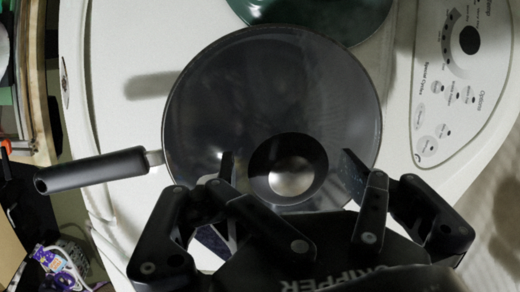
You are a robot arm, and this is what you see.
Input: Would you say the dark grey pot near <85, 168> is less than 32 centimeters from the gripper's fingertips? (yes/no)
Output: Yes.
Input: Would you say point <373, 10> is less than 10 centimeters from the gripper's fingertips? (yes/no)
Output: No.
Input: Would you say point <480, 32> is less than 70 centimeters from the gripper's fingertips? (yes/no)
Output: Yes.
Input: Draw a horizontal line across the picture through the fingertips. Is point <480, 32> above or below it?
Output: Above.
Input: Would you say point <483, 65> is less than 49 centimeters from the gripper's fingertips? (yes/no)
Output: Yes.
